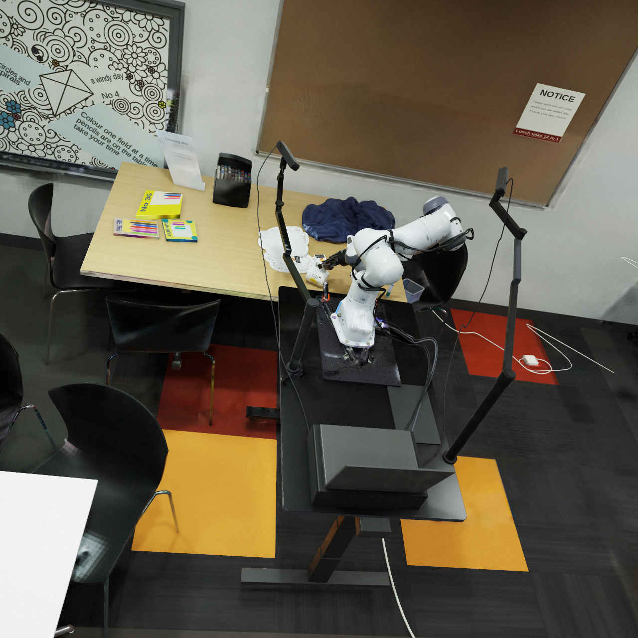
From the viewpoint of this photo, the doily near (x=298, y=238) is 9.6 ft away.
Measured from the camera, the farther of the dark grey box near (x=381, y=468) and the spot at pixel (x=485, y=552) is the spot at pixel (x=485, y=552).
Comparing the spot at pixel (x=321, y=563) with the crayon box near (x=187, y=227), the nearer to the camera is the spot at pixel (x=321, y=563).
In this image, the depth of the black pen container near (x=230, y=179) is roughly 9.8 ft.
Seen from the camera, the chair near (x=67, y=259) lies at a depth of 9.6 ft.
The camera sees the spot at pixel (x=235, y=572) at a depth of 8.0 ft.
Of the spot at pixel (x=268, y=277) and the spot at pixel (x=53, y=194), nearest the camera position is the spot at pixel (x=268, y=277).
